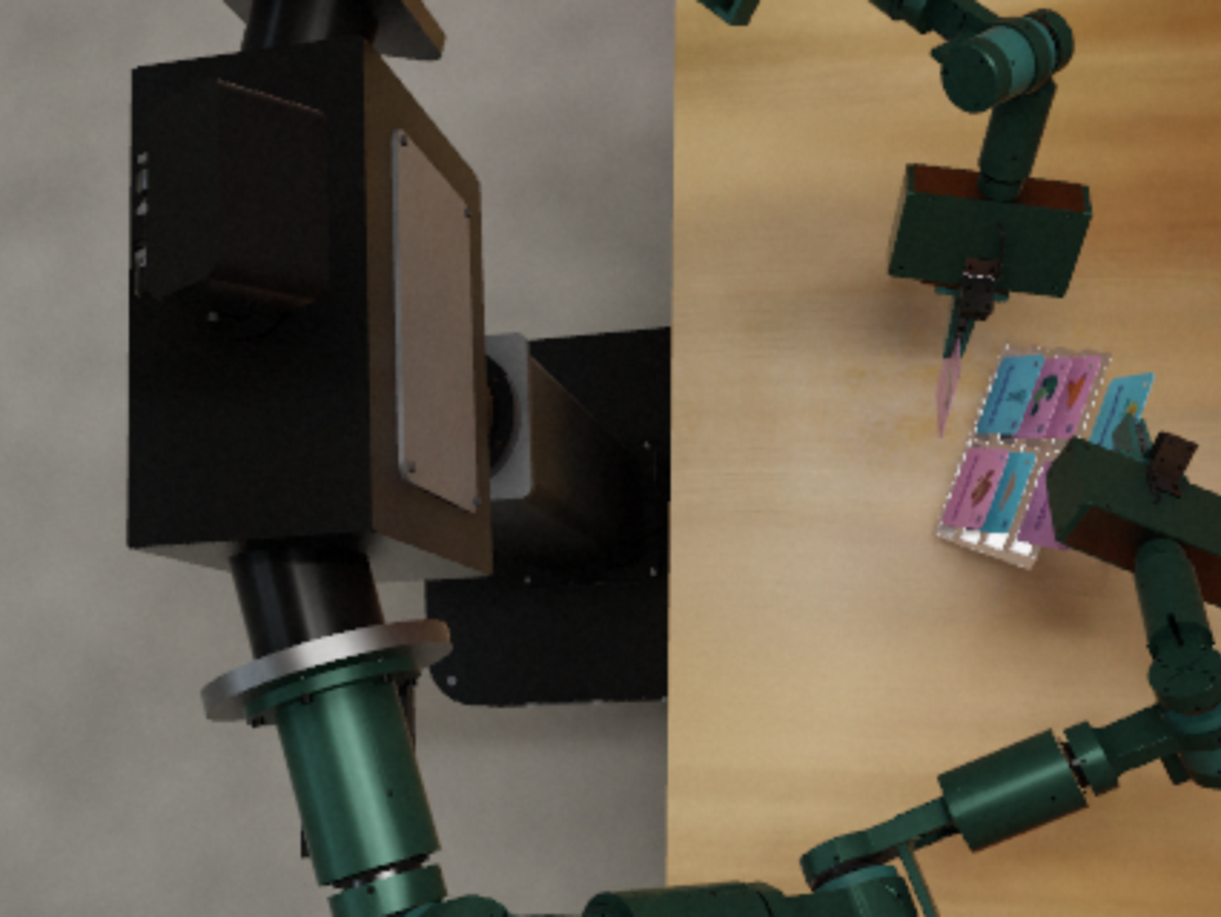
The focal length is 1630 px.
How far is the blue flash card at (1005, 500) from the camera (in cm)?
149.6
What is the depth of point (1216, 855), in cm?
148.3
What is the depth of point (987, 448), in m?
1.553
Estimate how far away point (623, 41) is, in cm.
255.2
